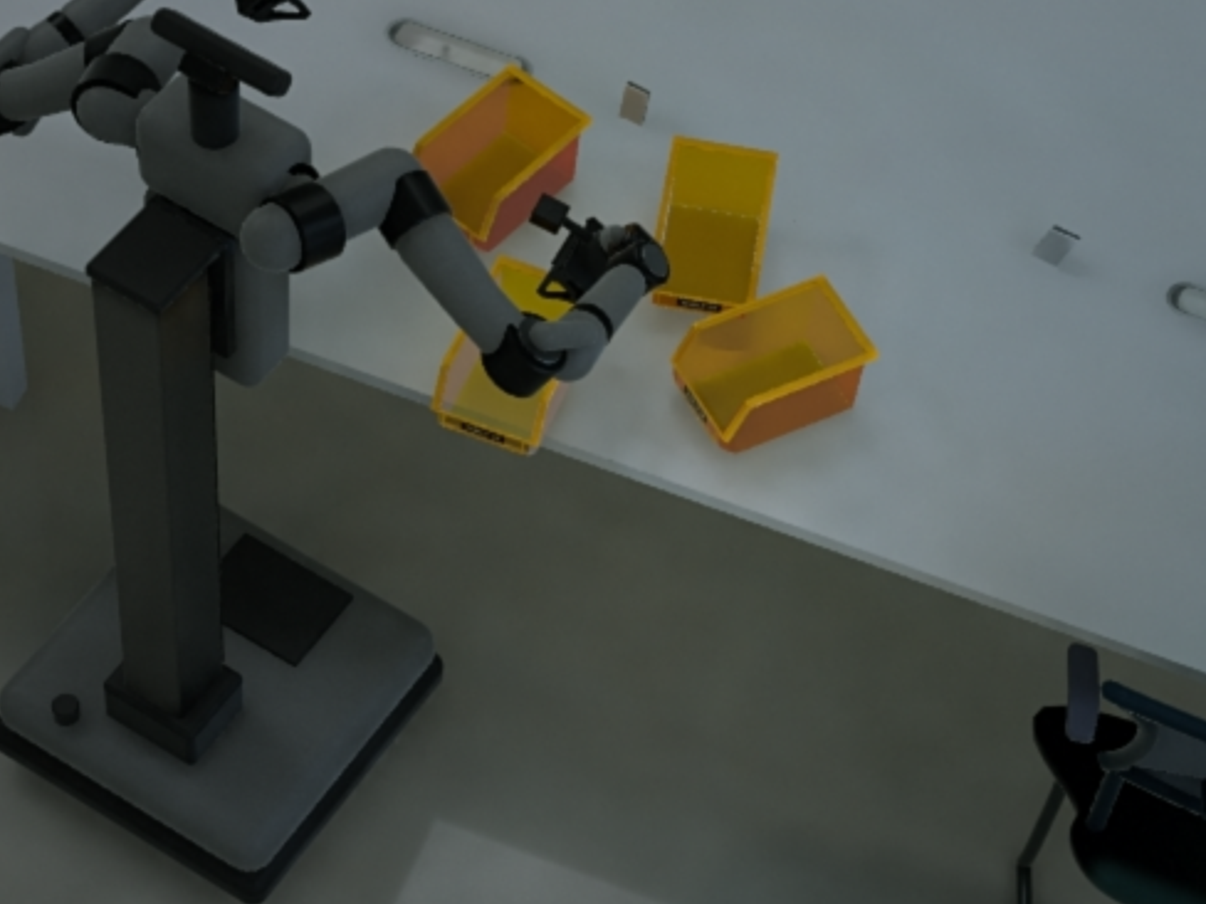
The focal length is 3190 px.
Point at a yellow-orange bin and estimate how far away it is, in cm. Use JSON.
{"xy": [772, 347], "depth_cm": 435.9}
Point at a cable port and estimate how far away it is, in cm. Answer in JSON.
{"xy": [490, 62], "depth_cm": 463.1}
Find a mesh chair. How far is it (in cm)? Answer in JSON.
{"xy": [1189, 803], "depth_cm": 418.6}
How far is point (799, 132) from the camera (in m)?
4.617
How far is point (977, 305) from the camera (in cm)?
445.9
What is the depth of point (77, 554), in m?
4.953
